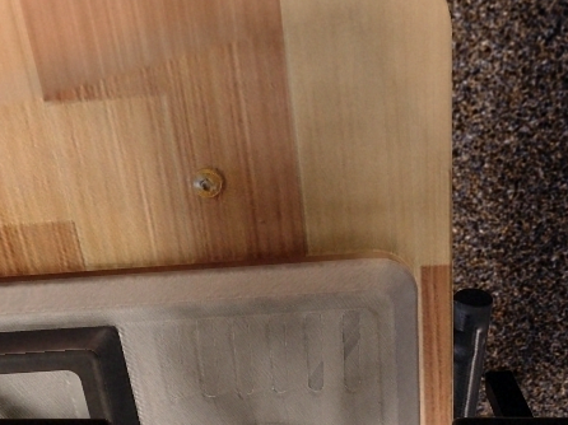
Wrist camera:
**Question:** Need to know the nearer one: the surface at <518, 332> or the surface at <184, 197>. Tell me briefly.
**Answer:** Pretty sure it's the surface at <184, 197>.

**Question:** From where this photo was taken, how far away is the surface at <187, 336>? Round it. Tell me briefly.
**Answer:** 15 centimeters from the camera.

**Question:** Quick one: depth of the surface at <129, 108>? Round it. Tell me briefly.
**Answer:** It's about 14 centimeters away.

